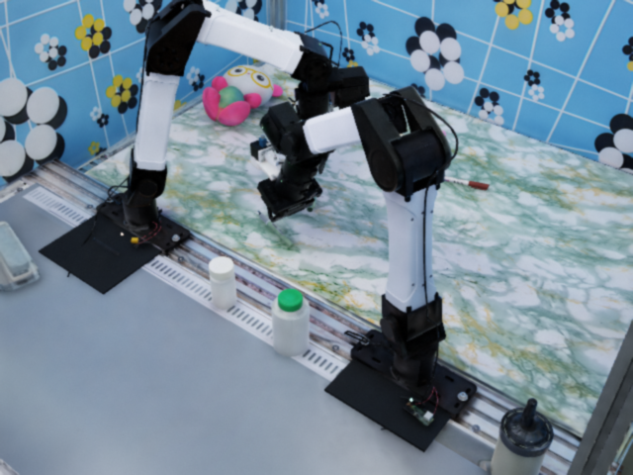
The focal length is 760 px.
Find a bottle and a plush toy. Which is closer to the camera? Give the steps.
Bottle: pixel (283, 331), depth ~ 119.3 cm
Plush toy: pixel (229, 91), depth ~ 174.6 cm
Compare the depths: 119.3 < 174.6
Closer: bottle
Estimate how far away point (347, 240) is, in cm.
145.5
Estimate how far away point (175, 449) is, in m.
1.098
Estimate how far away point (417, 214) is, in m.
1.022
